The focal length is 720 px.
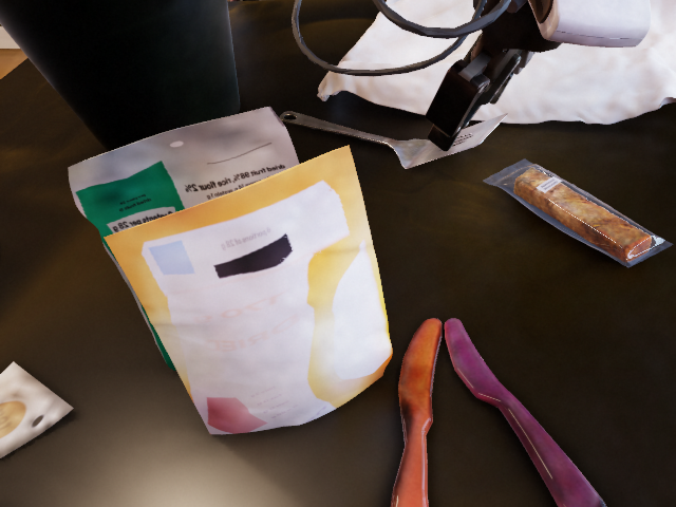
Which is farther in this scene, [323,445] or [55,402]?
[55,402]

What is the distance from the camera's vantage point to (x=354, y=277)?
0.429 metres

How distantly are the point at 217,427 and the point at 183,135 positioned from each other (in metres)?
0.204

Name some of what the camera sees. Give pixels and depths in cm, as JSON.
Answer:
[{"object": "white orange snack pouch", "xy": [224, 274], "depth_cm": 40.3}, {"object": "purple plastic knife", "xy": [565, 489], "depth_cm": 41.5}, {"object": "wrapped snack bar", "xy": [621, 239], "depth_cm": 53.2}, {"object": "orange plastic knife", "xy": [413, 479], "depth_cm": 43.8}, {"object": "metal spatula", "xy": [415, 153], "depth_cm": 69.5}]

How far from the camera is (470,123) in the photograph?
2.354 ft

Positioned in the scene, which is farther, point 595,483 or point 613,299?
point 613,299

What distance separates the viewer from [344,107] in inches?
31.08

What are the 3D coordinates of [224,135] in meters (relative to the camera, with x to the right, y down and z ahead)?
(-0.068, -0.070, 0.427)

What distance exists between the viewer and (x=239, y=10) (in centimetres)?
104.9

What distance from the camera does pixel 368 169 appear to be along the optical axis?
69.6cm

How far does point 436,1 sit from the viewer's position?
2.962 ft

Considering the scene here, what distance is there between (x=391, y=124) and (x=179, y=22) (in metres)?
0.233

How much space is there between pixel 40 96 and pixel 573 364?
80.0cm

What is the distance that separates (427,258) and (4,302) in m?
0.392

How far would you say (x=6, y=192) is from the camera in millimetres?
807

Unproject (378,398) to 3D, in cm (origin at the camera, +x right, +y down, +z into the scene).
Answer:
(2.8, 10.1, 49.8)

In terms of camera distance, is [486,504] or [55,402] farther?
[55,402]

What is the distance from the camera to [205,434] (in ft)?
1.663
